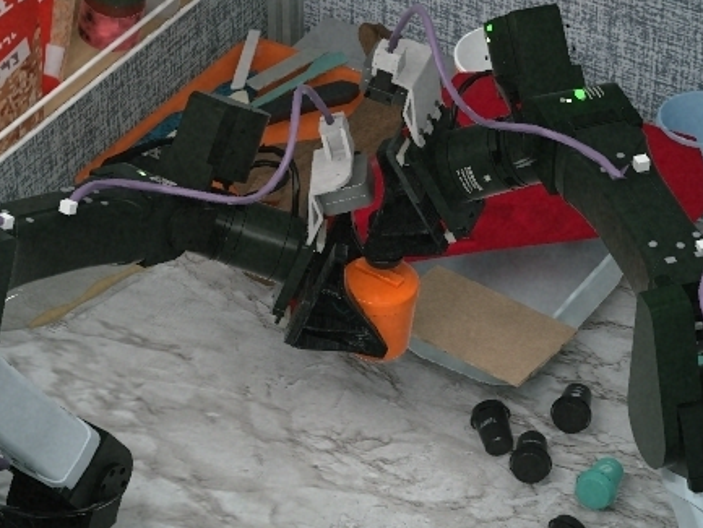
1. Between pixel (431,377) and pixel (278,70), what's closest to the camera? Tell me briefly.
It's pixel (431,377).
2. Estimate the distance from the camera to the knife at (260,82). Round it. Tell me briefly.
The camera is 2.6m from the knife at (260,82).
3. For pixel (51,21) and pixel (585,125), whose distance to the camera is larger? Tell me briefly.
Pixel (51,21) is further away.
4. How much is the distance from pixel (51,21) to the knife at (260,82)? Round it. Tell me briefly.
It's about 0.4m.
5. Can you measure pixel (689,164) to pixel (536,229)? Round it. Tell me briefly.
Roughly 0.2m.
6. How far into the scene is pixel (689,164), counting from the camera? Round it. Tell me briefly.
Roughly 2.3m.
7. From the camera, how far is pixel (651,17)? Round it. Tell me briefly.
The camera is 2.5m from pixel (651,17).
